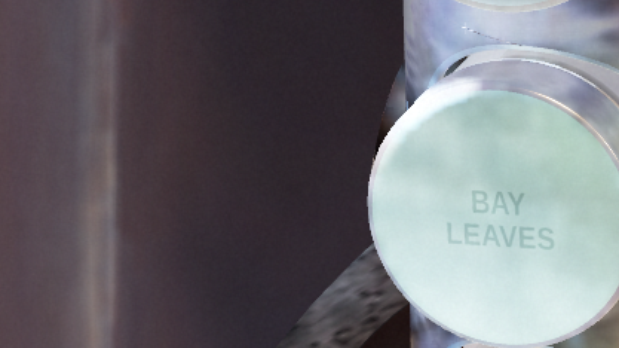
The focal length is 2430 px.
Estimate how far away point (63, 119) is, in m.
0.46
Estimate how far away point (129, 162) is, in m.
0.53
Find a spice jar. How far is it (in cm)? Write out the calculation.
Location: (498, 223)
Endpoints: (445, 330), (586, 62)
Apparent size = √((586 − 445)² + (330 − 62)²) = 303 px
Actual size ≈ 4.8 cm
Depth = focal length × actual size / apparent size = 2430 × 4.8 / 303 = 38.5 cm
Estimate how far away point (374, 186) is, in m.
0.39
